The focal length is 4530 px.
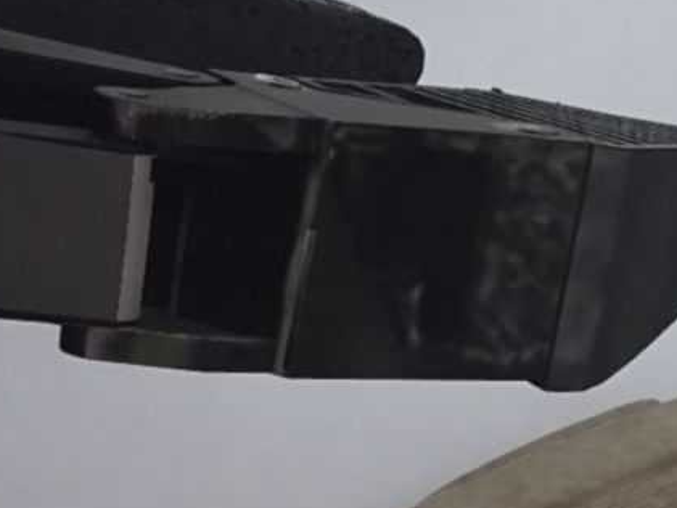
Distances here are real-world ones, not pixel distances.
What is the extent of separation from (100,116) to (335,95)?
0.031m

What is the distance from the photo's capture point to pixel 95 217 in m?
0.440

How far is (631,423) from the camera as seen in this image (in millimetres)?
864

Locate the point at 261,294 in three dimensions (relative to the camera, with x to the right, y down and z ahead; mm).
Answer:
(-8, 4, 448)

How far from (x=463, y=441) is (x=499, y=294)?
0.449m

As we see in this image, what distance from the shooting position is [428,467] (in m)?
0.899

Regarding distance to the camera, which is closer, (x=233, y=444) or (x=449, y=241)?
(x=449, y=241)

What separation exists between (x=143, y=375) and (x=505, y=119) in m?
0.465

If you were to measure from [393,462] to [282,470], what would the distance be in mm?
22

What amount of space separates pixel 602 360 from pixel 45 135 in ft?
0.219

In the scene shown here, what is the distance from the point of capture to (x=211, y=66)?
560 mm

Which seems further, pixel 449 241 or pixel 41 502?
pixel 41 502

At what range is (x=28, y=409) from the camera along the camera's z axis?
3.001ft

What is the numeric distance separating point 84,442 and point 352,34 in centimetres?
34.9

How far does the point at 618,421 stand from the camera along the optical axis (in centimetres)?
86.4

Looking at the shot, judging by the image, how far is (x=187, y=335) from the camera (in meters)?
0.445

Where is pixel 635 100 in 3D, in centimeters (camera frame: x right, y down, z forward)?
(6.6, -3.4, 100.3)

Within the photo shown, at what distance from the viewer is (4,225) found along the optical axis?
0.438 meters

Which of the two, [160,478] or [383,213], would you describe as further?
[160,478]

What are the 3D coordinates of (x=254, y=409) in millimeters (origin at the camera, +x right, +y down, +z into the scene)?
(-17, 31, 914)

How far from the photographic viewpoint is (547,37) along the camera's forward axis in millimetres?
1023
